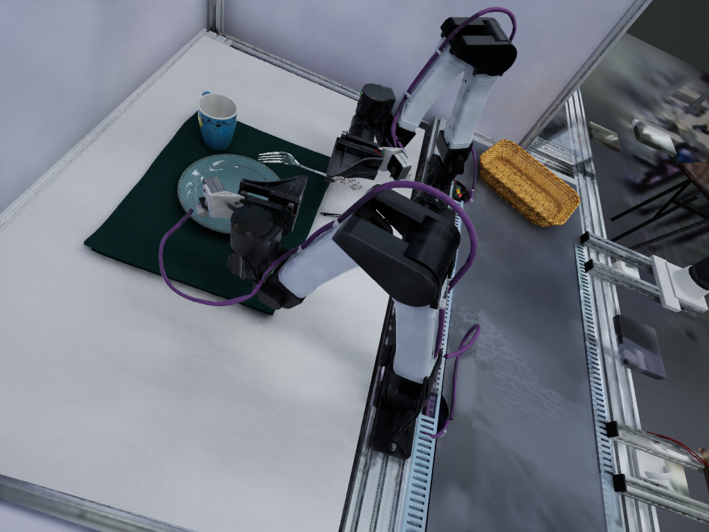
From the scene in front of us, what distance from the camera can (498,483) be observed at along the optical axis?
2.331 ft

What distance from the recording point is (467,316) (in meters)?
0.887

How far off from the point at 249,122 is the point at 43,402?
0.732 m

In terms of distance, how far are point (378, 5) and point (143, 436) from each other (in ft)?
3.723

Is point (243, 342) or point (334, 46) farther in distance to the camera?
point (334, 46)

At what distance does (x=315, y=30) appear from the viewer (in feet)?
3.808

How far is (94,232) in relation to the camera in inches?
28.44

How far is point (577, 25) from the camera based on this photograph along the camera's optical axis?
3.288 feet

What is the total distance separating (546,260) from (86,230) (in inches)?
41.84

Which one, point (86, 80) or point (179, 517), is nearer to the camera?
point (179, 517)

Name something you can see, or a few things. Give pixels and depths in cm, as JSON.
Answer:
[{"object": "wicker basket", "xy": [518, 197], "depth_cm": 109.0}, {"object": "blue mug", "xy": [219, 110], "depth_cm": 90.3}]

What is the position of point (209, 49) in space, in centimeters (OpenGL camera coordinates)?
(-40.8, 60.8, -111.7)

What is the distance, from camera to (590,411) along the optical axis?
0.849 meters

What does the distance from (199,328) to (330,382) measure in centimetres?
25.2

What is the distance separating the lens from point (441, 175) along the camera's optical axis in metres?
1.034

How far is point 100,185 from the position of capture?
0.791 metres

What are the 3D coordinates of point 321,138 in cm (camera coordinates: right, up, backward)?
(-8.8, 33.8, -105.8)

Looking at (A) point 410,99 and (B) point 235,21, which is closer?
(A) point 410,99
